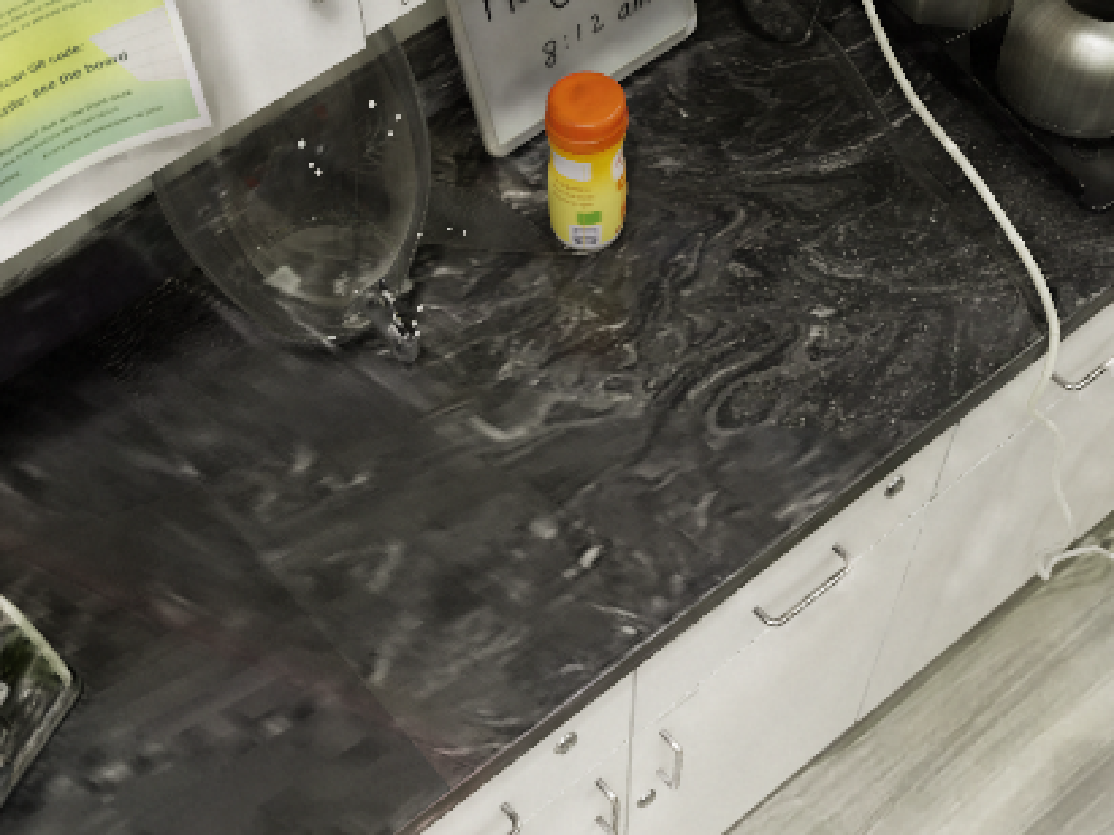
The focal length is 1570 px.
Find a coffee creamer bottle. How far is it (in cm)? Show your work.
Location: (592, 212)
Edges: (548, 193), (625, 193)
Apparent span = 625 - 548 = 77 px
Physical span ≈ 7.1 cm
Depth = focal length · physical span / apparent span = 1570 · 7.1 / 77 = 144.8 cm
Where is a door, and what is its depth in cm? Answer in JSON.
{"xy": [800, 660], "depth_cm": 165.3}
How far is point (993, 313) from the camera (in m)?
1.425
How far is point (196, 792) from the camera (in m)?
1.251
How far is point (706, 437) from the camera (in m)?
1.383
